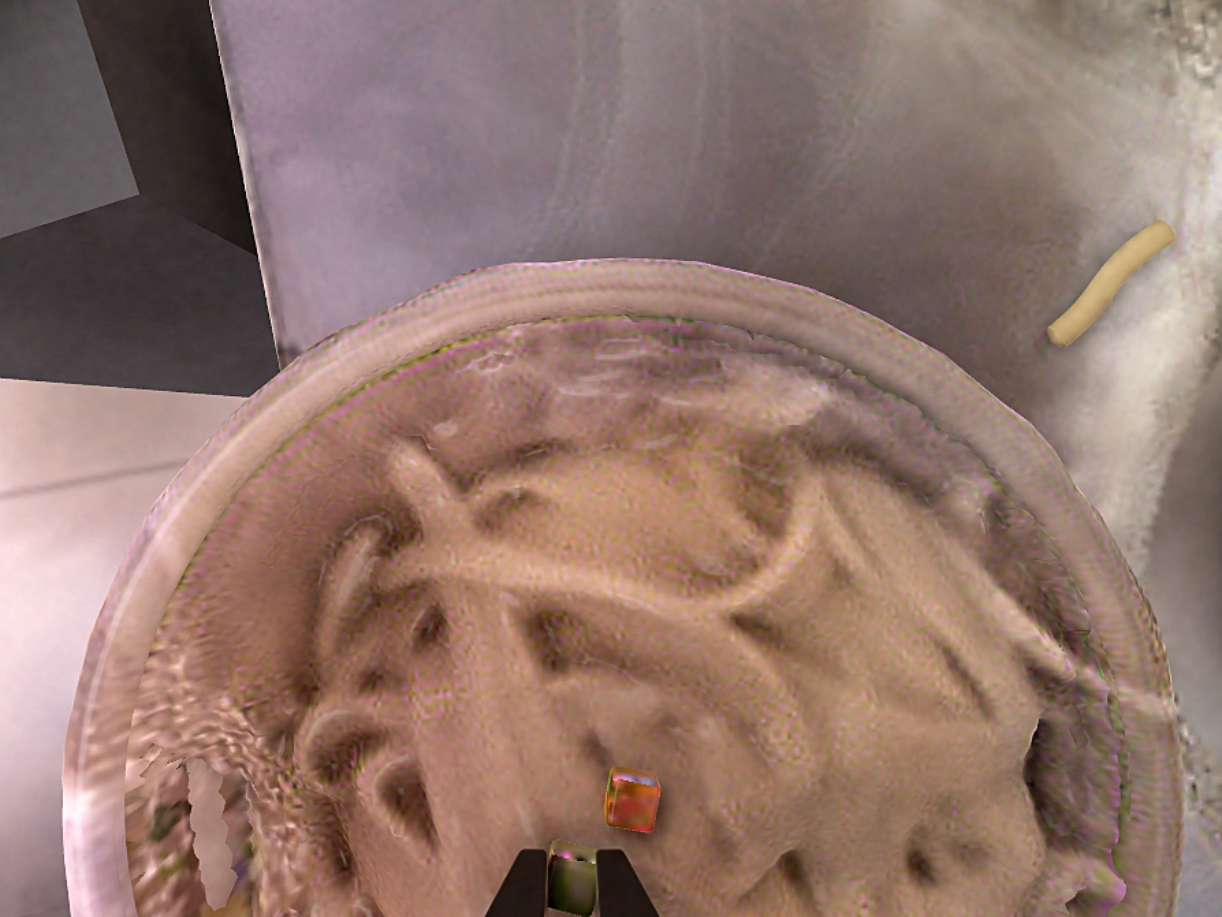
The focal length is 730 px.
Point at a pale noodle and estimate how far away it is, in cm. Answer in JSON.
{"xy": [1152, 234], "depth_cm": 18.8}
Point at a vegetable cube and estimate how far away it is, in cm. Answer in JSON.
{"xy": [623, 796], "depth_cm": 11.8}
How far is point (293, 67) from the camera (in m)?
0.19
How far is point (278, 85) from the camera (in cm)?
19.1
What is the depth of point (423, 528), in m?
0.14
